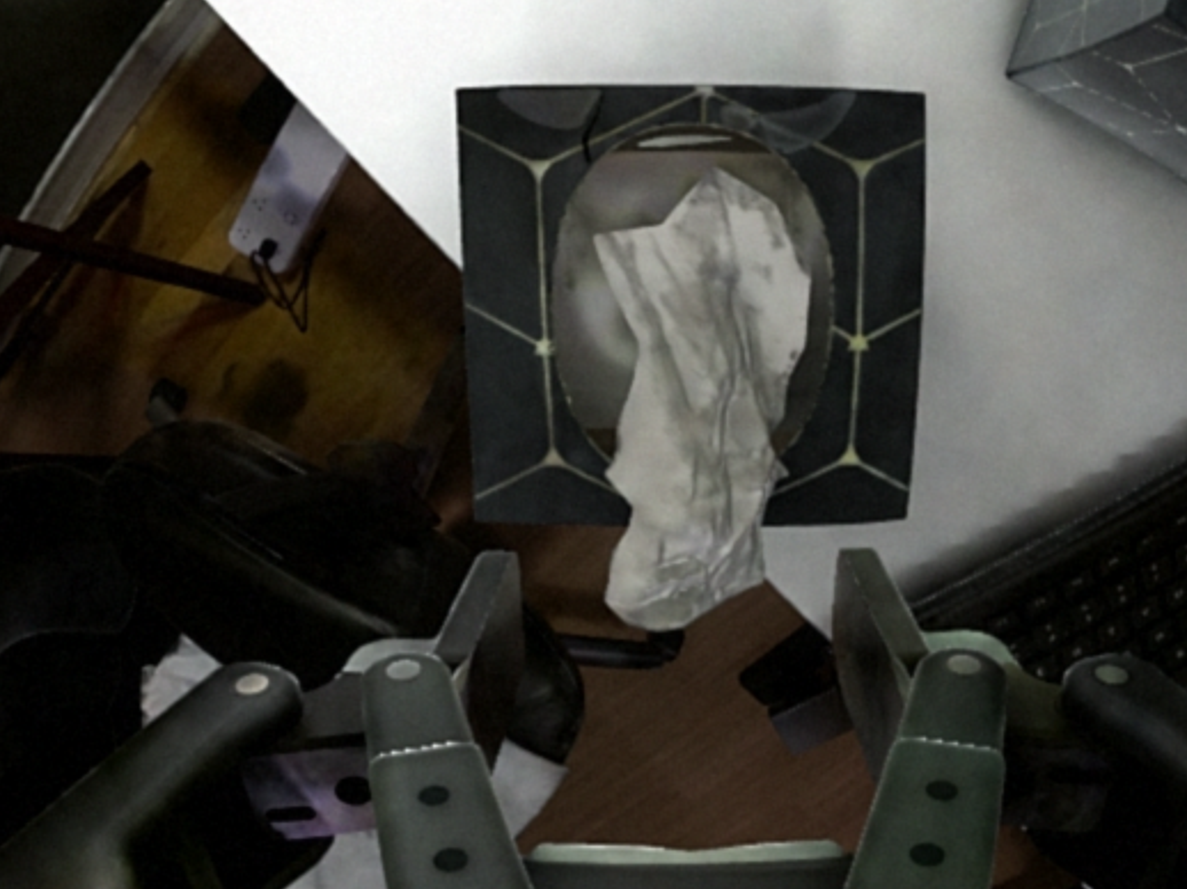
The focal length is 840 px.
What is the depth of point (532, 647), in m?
0.736
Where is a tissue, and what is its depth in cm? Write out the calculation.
Location: (684, 553)
Edge pixels: (700, 199), (713, 607)
Size in pixels = sqrt((713 - 700)^2 + (607 - 199)^2) = 408 px
Physical size ≈ 9.5 cm
Distance from the camera = focal length * physical size / size in pixels = 840 * 9.5 / 408 = 19.6 cm
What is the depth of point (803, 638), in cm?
116.2
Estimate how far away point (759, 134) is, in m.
0.188
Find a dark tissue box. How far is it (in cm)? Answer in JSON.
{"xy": [1178, 40], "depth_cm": 18.7}
